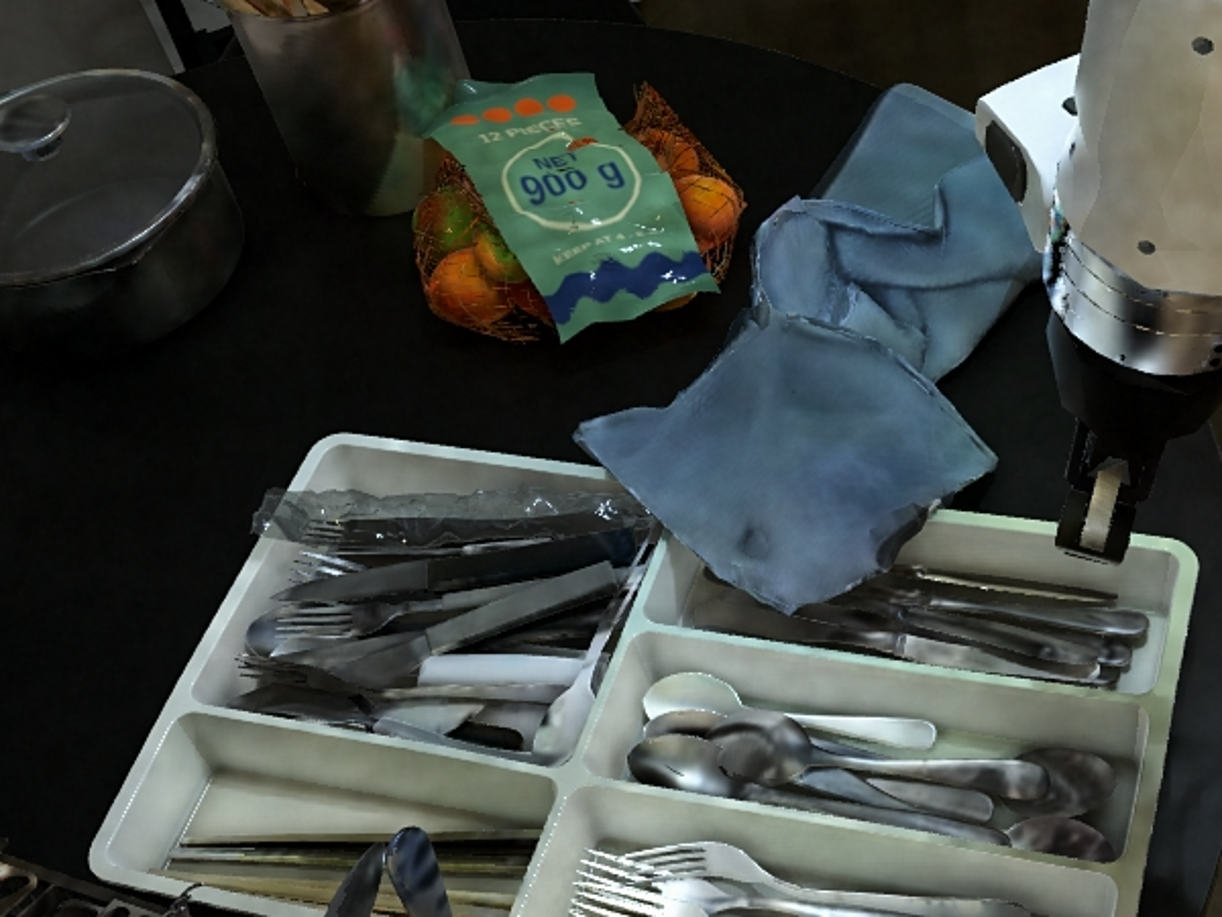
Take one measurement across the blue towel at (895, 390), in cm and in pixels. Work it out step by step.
True size: about 17.6 cm
Edge pixels: (751, 259), (985, 472)
Apparent size = sqrt((985 - 751)^2 + (472 - 259)^2) = 316 px
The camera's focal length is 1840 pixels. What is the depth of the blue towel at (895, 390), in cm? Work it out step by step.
Depth = focal length * true size / apparent size = 1840 * 17.6 / 316 = 102.5 cm
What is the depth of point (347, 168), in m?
1.197
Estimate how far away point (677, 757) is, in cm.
92.6
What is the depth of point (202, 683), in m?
0.954
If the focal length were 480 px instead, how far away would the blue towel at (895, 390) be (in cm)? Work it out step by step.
Depth = focal length * true size / apparent size = 480 * 17.6 / 316 = 26.7 cm
